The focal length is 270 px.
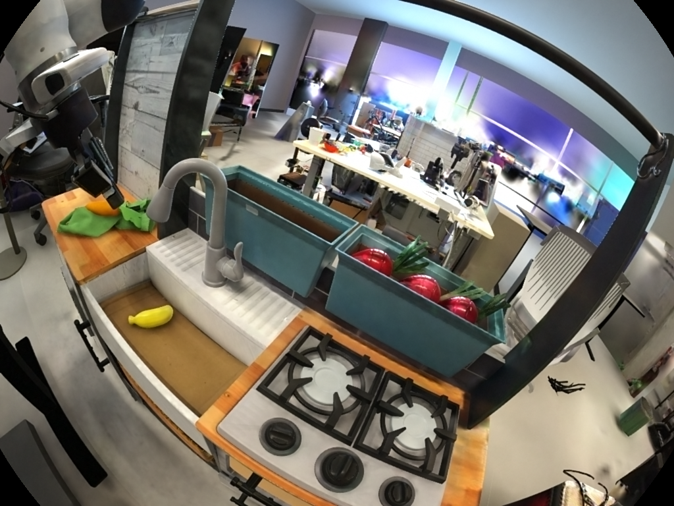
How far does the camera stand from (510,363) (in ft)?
1.10

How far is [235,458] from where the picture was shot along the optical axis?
0.743 feet

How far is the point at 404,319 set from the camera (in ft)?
1.16

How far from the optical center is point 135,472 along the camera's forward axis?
0.43 m

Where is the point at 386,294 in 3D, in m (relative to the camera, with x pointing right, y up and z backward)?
(0.065, -0.054, -0.347)

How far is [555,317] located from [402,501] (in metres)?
0.31

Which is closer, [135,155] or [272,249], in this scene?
[272,249]

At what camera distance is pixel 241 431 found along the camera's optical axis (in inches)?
9.65

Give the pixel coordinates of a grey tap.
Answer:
(155, 213)

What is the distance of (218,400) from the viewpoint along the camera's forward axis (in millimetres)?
279

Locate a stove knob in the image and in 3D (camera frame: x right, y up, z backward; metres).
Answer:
[335, 466], at (-0.002, -0.234, -0.231)

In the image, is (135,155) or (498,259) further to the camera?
(498,259)

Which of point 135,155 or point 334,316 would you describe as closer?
point 334,316

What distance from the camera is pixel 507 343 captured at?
1316mm

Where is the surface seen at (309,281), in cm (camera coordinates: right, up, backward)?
(-4.2, -4.2, -39.9)

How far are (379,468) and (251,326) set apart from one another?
27.8 cm

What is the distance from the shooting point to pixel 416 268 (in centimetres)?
36.3

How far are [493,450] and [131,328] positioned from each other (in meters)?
1.37

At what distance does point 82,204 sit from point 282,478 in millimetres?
731
